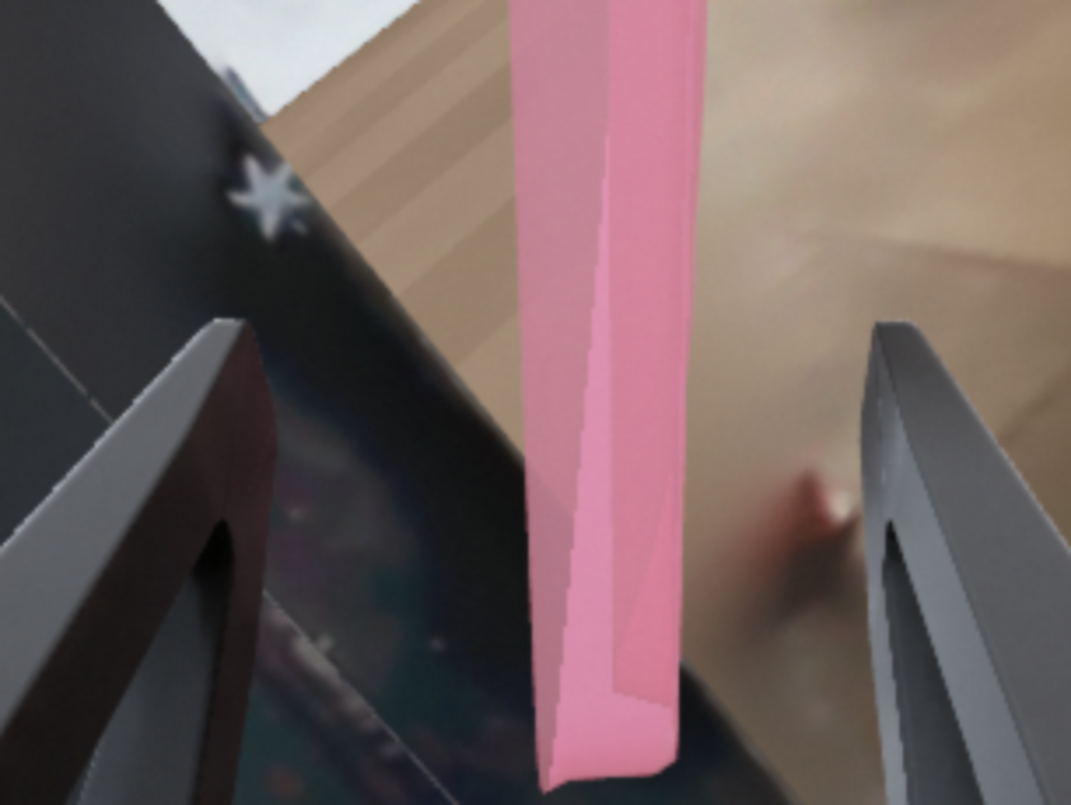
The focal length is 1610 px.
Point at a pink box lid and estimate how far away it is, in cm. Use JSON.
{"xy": [600, 253], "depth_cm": 14.6}
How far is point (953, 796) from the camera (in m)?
0.111
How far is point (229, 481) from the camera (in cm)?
11.7
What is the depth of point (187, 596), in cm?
11.7
